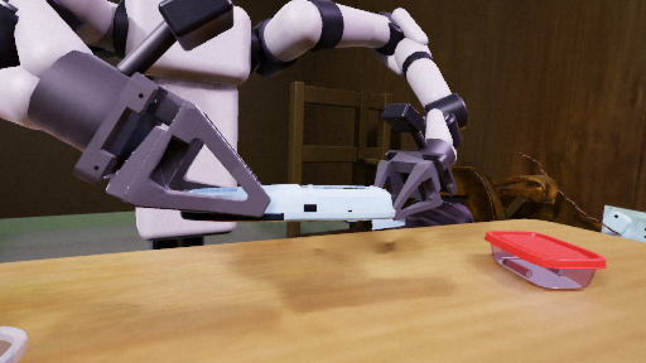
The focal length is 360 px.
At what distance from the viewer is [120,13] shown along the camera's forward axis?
1.800 feet

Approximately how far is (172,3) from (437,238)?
510mm

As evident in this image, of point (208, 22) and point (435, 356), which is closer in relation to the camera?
point (208, 22)

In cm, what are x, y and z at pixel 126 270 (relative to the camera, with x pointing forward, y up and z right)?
(40.7, -9.9, -21.9)

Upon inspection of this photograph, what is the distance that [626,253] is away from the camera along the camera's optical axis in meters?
0.55

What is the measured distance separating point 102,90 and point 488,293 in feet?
1.27

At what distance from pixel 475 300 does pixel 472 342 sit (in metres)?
0.09

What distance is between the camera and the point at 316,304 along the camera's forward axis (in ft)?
1.12

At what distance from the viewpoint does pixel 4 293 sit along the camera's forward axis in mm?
339

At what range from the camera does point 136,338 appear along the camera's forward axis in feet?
0.90

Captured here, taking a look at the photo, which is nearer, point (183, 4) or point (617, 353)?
point (183, 4)

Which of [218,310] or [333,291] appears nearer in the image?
[218,310]

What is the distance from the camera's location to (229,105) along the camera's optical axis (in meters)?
0.66

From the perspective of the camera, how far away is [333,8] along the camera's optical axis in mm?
649

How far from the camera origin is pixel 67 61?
0.21 meters

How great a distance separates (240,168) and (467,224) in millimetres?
596

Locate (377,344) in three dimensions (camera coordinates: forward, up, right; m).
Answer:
(0.277, -0.124, 0.042)
